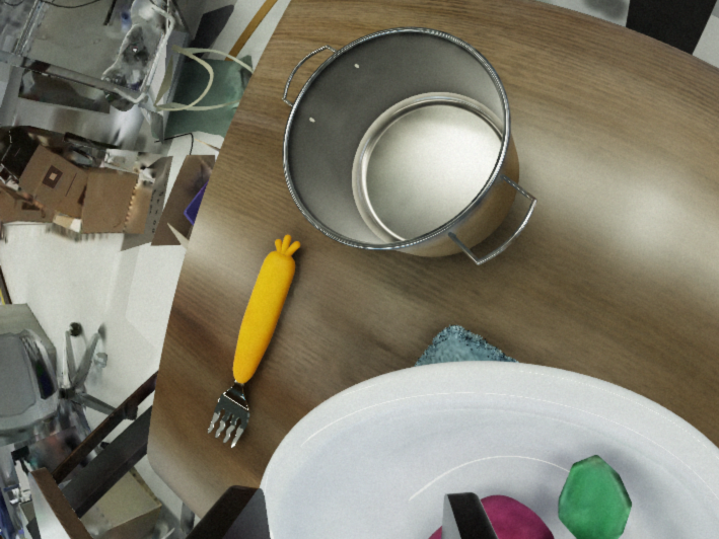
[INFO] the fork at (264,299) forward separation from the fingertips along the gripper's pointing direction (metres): 0.15
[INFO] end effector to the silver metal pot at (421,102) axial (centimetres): 13
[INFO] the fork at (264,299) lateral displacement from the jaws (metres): left by 0.07
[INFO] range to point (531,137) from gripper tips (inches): 7
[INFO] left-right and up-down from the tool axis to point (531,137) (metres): right by 0.08 / up by 0.13
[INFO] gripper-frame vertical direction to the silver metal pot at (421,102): up
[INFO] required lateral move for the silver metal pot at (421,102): right
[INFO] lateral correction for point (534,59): right
